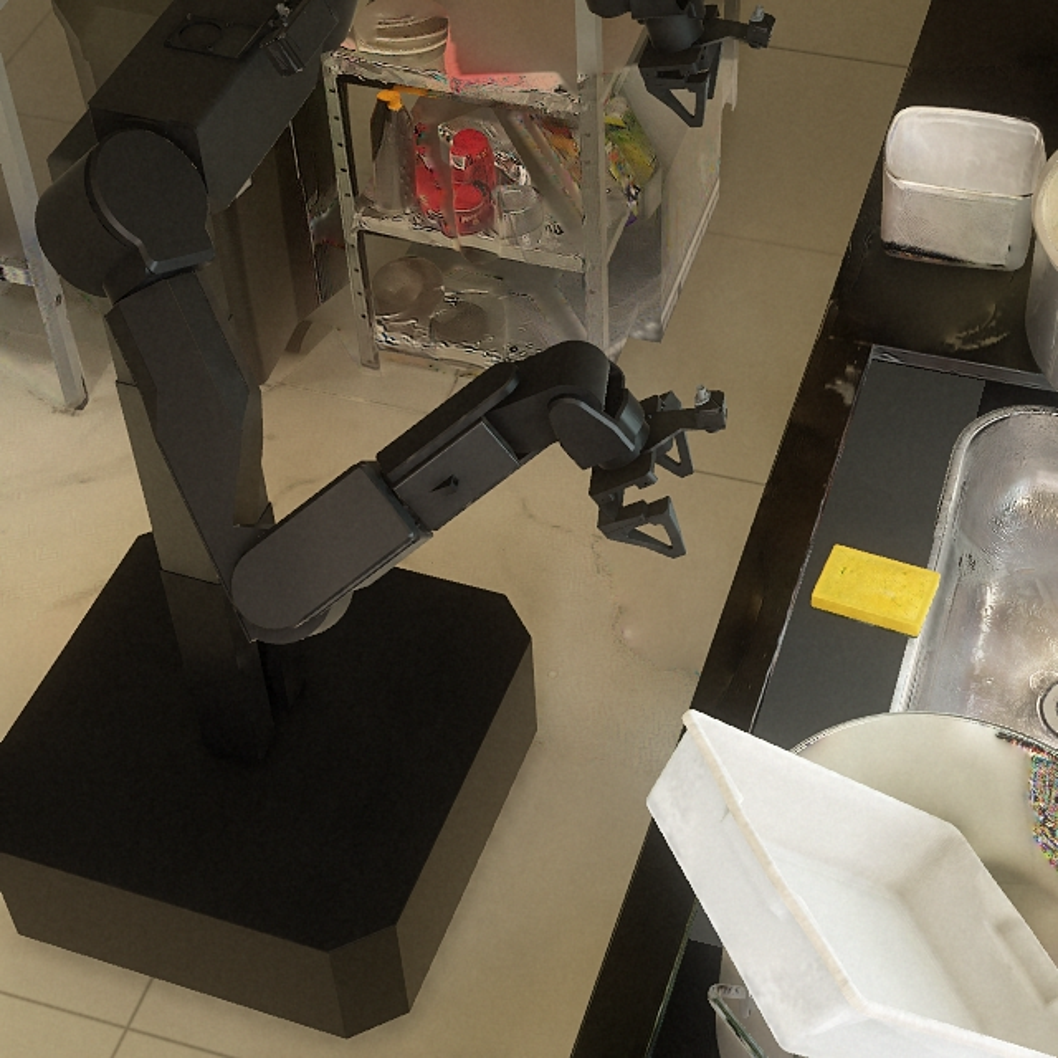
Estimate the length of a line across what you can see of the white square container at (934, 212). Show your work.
Real span: about 17.5 cm
Edge pixels: (954, 266), (971, 109)
Span in pixels = sqrt((971 - 954)^2 + (266 - 109)^2) = 158 px
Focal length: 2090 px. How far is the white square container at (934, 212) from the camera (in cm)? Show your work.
Distance = focal length * real span / span in pixels = 2090 * 17.5 / 158 = 231.5 cm
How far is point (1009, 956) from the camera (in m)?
1.737
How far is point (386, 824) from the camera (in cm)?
265.2
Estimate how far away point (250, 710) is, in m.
2.651
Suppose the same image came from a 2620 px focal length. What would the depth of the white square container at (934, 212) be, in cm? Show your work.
Distance = focal length * real span / span in pixels = 2620 * 17.5 / 158 = 290.2 cm
